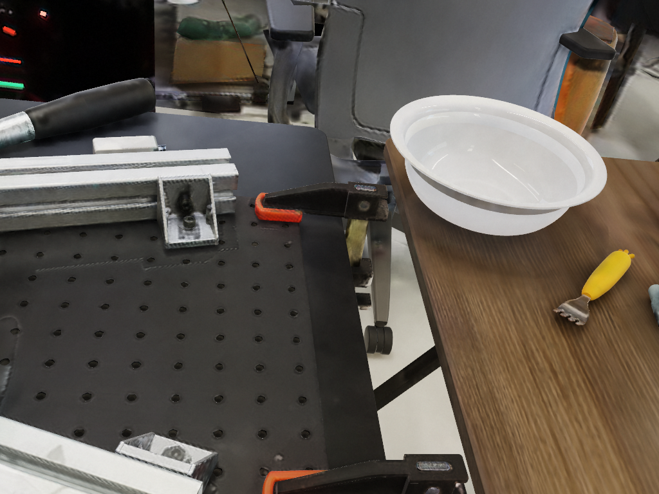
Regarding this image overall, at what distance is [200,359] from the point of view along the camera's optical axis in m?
0.449

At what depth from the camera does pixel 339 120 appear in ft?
4.137

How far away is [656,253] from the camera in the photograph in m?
0.708

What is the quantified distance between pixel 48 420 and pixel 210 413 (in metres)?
0.089

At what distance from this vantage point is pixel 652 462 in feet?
1.628

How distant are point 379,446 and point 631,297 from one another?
33.1 centimetres

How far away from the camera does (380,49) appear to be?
1200 millimetres

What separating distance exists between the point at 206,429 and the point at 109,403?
0.193 feet

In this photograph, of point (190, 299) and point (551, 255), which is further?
point (551, 255)

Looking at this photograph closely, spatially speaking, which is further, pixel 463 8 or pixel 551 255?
pixel 463 8

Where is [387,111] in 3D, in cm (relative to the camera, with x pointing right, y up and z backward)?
(10.2, 24.0, -125.6)

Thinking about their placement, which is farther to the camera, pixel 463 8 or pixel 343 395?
pixel 463 8

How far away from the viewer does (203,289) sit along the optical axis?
501 millimetres

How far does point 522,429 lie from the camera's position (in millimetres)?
502

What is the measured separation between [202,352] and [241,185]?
0.217 meters

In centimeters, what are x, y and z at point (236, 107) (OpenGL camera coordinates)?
(-29.4, 44.0, -224.1)

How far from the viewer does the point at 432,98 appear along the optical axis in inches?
29.50
